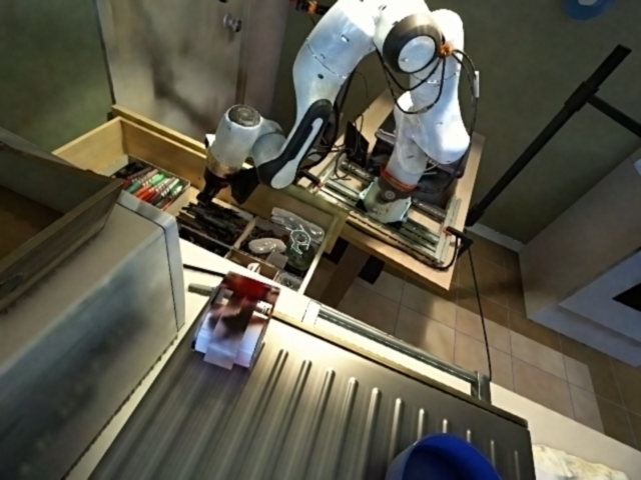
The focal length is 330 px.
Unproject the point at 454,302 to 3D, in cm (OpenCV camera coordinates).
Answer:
(84.4, 39.5, 208.9)

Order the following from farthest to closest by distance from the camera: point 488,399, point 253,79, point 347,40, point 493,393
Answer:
point 253,79
point 493,393
point 347,40
point 488,399

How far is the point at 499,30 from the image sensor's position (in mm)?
1747

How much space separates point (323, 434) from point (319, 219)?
755 millimetres

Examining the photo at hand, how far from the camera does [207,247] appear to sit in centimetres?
94.8

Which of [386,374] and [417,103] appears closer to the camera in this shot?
[386,374]

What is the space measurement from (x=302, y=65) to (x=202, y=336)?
1.854ft

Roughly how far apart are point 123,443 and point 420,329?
1.794 metres

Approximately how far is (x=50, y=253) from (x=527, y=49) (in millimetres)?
2241

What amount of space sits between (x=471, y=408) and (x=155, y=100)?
1398 millimetres

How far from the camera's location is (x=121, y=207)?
0.379 meters

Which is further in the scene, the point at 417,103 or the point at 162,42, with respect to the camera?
the point at 162,42

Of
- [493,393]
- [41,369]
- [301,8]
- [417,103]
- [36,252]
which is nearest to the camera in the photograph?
[36,252]

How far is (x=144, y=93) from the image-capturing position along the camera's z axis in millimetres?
1193

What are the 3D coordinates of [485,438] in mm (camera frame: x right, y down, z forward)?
(185, 223, 371)

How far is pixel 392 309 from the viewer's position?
6.307 feet

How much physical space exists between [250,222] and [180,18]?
82.5 cm

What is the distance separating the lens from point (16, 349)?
0.871ft

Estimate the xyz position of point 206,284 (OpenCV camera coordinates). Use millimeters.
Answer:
(-234, 92, 681)

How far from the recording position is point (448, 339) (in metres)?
1.895

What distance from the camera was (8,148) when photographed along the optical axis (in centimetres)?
33.3

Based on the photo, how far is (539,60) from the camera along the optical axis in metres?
1.777

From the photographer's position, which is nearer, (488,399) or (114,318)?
(114,318)
